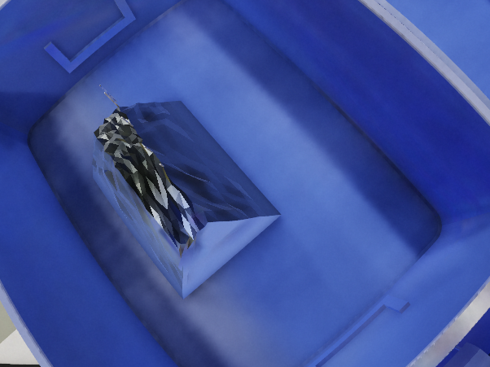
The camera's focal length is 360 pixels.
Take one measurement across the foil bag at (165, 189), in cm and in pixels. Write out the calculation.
Physical span ≈ 12.4 cm
Edges: (125, 225), (218, 144)
Span in the image = √((218 - 125)² + (225 - 144)²) = 123 px
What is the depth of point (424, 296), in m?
0.24
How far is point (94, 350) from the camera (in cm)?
22.8
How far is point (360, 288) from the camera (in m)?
0.34
